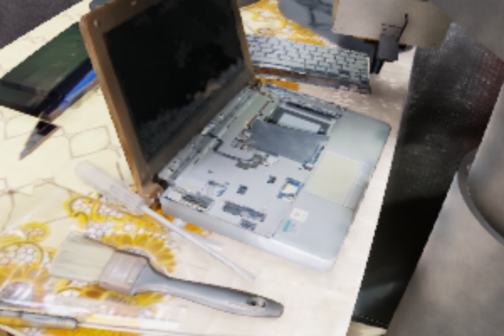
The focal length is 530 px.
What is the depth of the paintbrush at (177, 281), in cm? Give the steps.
Real size ~ 20.3 cm
Opposite edges: (55, 252), (283, 307)
Size in pixels = sqrt((283 - 55)**2 + (307 - 252)**2) = 235 px
Distance from the camera = focal length * real size / size in pixels = 530 * 20.3 / 235 = 45.8 cm
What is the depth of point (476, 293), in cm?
35.1
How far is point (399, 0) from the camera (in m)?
0.585
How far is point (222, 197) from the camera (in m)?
0.503
